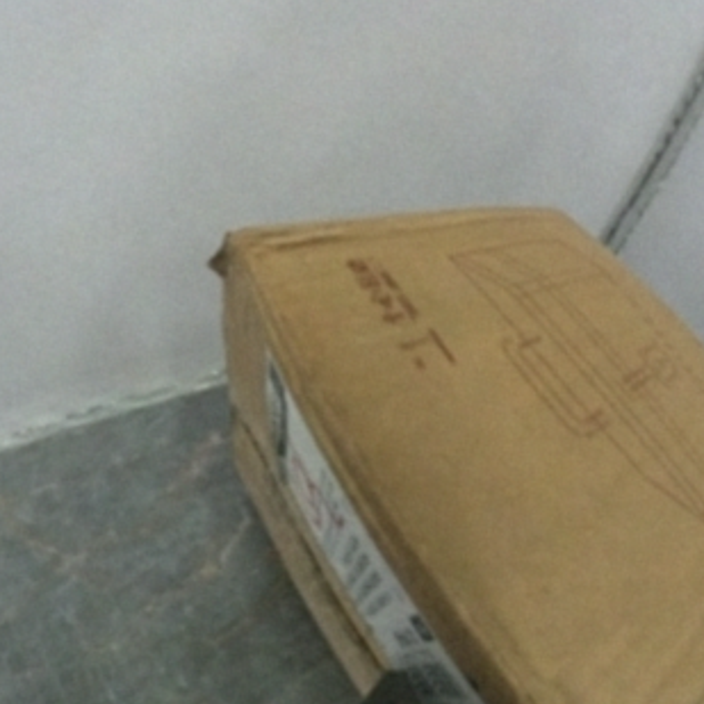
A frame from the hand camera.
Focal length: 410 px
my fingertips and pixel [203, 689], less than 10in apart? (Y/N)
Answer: Y.
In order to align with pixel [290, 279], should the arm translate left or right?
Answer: I'd say left.
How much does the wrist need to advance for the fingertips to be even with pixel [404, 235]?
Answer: Looks like 8.7cm.
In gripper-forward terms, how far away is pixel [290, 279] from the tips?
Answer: 4.9cm in the pointing direction.
